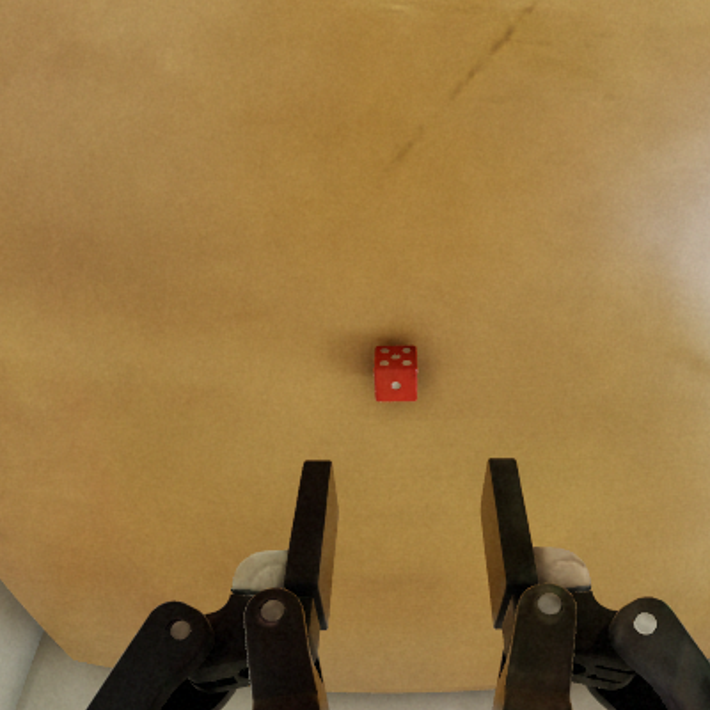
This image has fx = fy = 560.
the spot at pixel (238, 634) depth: 100 mm
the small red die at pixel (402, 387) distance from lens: 185 mm
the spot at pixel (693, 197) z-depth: 153 mm
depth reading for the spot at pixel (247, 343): 197 mm
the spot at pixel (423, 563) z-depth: 265 mm
